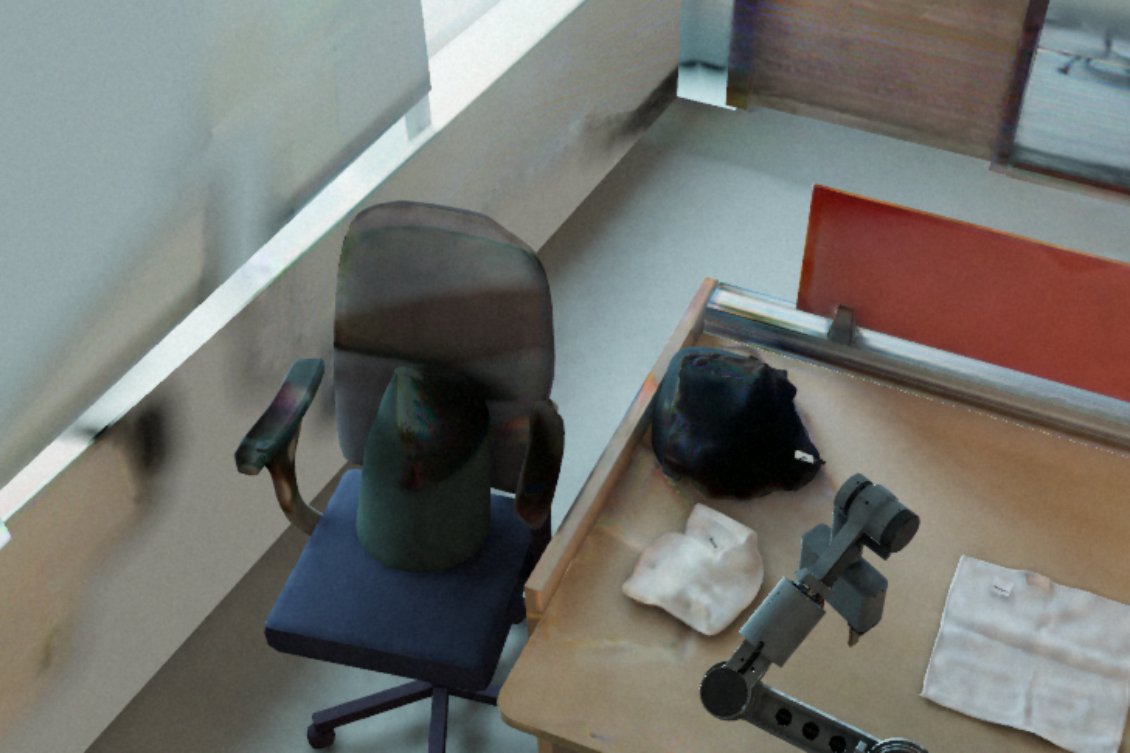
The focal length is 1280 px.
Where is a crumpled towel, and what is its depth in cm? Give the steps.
Location: (728, 564)
Edges: (652, 543), (754, 597)
Apparent size = √((754 - 652)² + (597 - 543)²) = 115 px
True size ≈ 20.0 cm
Depth = focal length · true size / apparent size = 1280 · 20.0 / 115 = 222.6 cm
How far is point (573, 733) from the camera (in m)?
1.927
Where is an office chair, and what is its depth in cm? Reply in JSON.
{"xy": [457, 623], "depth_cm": 227.8}
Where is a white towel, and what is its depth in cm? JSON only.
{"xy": [1015, 632], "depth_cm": 207.5}
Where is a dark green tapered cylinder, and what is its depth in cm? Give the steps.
Location: (447, 447)
Edges: (422, 572), (425, 366)
Apparent size = √((425 - 422)² + (572 - 366)²) = 206 px
True size ≈ 39.1 cm
Depth = focal length · true size / apparent size = 1280 · 39.1 / 206 = 243.0 cm
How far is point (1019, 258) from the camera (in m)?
2.264
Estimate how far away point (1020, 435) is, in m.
2.417
